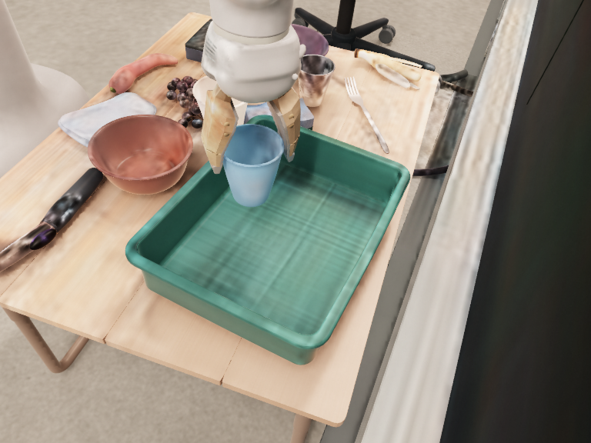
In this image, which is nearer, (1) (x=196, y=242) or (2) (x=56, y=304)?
(2) (x=56, y=304)

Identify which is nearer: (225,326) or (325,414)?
(325,414)

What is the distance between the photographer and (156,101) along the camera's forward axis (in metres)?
0.88

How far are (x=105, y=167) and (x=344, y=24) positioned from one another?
1187 millimetres

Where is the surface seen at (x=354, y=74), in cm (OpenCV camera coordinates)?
(12.3, -30.8, 99.3)

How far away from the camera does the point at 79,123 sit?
0.80m

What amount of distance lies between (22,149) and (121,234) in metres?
0.53

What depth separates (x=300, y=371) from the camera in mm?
555

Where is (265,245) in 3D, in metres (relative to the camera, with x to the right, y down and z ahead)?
(-0.043, 0.034, 0.669)

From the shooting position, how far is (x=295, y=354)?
532mm

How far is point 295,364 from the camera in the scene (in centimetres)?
56.0

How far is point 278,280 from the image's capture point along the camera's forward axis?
0.63 meters

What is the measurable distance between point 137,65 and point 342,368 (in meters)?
0.68

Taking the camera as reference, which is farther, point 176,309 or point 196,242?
point 196,242

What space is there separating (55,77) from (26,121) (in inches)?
7.30

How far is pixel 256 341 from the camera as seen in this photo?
55.7 centimetres

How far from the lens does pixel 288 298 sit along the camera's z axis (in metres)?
0.61
